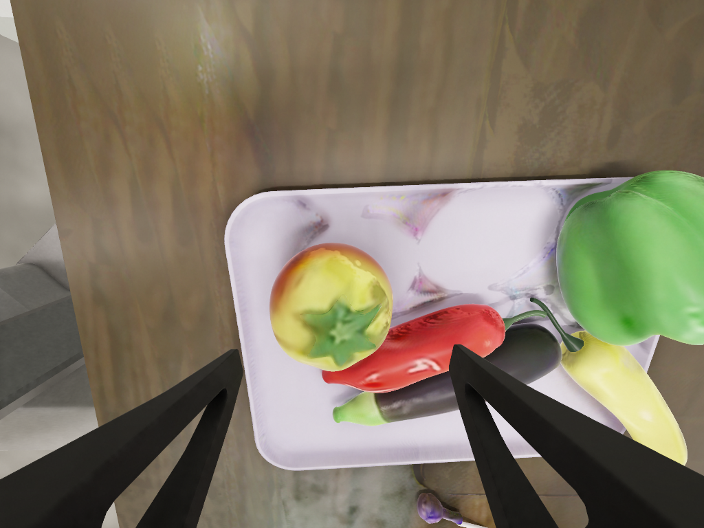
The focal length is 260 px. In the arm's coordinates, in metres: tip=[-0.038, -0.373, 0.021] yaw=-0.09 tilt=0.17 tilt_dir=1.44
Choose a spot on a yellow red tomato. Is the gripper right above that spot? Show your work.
Yellow red tomato: pixel (339, 282)
Going straight down, the gripper lands at: (345, 332)
Offset right in the picture ≈ -0.002 m
Offset up in the picture ≈ 0.026 m
Picture right, in the arm's axes = (cos(yaw), sin(yaw)) = (cos(-0.09), sin(-0.09)) = (0.996, -0.090)
Picture up, in the arm's axes = (-sin(yaw), cos(yaw)) = (0.090, 0.996)
Move = offset right × picture right + offset up × picture up = -0.002 × (0.996, -0.090) + 0.026 × (0.090, 0.996) = (0.000, 0.026) m
New position = tip + move = (-0.038, -0.373) + (0.000, 0.026) = (-0.038, -0.347) m
Length of the move = √(0.000² + 0.026²) = 0.026 m
Lined up (within 0.02 m)? 0.026 ≥ 0.02, so no
